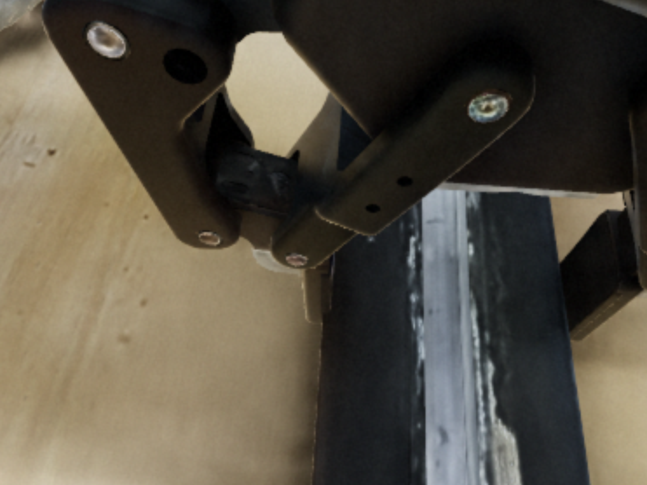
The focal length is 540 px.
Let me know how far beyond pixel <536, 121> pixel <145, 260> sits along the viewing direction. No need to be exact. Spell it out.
ten centimetres
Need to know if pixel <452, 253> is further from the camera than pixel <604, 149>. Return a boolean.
true
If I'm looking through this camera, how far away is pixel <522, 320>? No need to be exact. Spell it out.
fifteen centimetres
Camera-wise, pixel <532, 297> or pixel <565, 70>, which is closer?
pixel <565, 70>
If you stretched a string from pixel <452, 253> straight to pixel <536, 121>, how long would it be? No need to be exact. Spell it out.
nine centimetres
